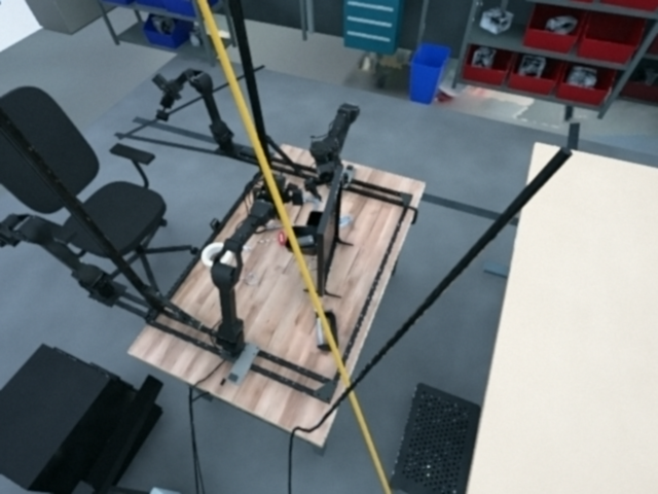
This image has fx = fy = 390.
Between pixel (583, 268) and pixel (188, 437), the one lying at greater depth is pixel (188, 437).
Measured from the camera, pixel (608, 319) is 1.4 metres away.
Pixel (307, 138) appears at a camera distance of 3.2 metres.
